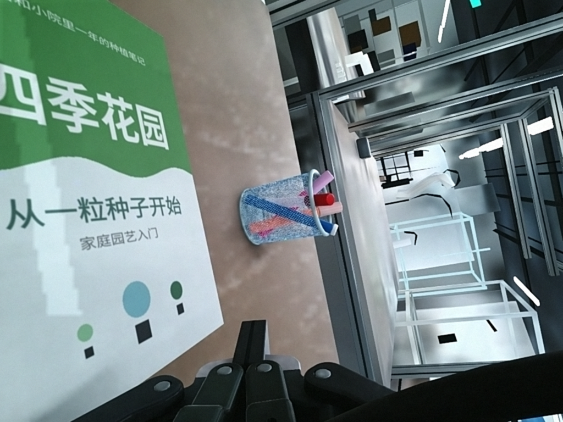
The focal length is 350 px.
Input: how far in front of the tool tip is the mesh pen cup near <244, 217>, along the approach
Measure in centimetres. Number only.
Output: 31.8
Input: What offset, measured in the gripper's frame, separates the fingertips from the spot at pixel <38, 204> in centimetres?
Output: left by 10.0, up by 6.2, forward by 1.0
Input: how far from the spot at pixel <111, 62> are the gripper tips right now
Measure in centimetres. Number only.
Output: 19.2
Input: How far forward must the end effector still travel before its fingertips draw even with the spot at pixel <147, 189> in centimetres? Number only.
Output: 7.9
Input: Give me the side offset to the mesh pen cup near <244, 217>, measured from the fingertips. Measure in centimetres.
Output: left by 3.6
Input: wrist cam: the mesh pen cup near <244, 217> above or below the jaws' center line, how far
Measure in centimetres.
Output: up by 1.7
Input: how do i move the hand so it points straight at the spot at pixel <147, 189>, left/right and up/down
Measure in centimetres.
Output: left by 7.6, up by 6.5
